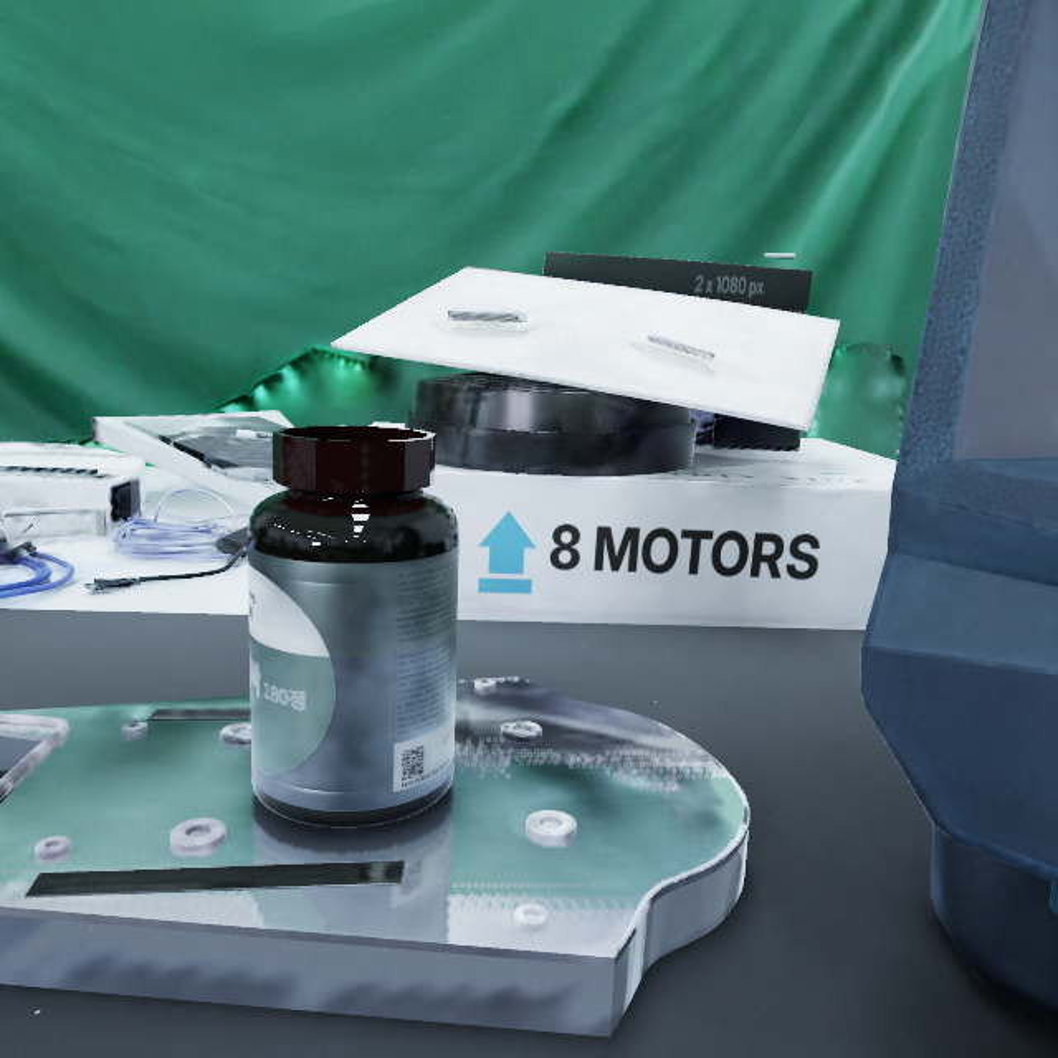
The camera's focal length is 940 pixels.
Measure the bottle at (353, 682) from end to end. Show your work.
Physical size ≈ 12.3 cm
Edges: (353, 426), (353, 826)
Size in the image = 826 - 426 = 400 px
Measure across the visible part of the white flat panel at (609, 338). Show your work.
Physical size ≈ 29.8 cm
Edges: (403, 302), (824, 376)
Size in the image = √((824 - 403)² + (376 - 302)²) = 427 px
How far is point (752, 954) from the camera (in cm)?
26.0
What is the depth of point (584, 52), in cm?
129.4
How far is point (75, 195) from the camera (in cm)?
132.0
